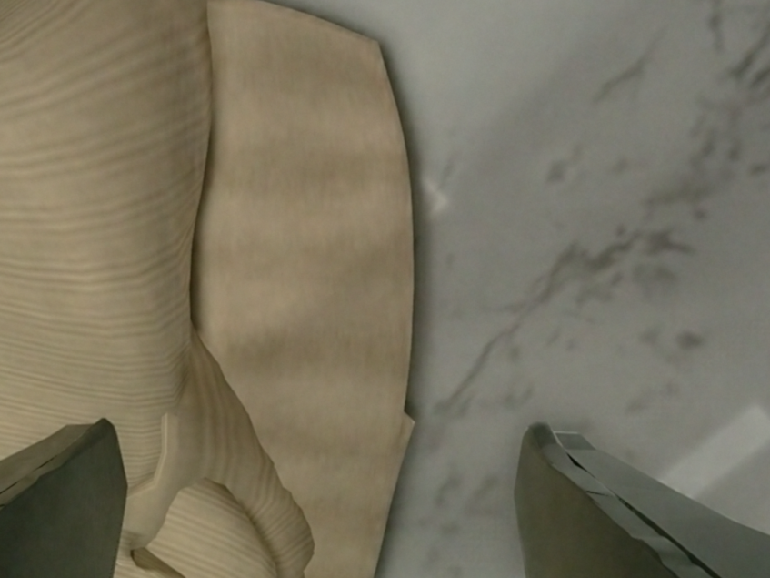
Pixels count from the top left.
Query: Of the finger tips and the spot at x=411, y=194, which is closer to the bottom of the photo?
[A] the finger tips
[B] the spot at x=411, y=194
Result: [A]
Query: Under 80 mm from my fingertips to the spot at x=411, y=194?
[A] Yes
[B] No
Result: [A]
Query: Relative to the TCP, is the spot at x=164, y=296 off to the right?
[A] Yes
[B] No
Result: [B]
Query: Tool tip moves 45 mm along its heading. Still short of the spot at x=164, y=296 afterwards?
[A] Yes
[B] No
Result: [B]
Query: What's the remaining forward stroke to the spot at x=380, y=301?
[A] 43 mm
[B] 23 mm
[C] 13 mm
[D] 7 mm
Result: [B]
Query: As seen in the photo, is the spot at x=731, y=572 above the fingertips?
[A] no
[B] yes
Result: [A]
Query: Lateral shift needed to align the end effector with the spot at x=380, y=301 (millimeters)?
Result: 7 mm right
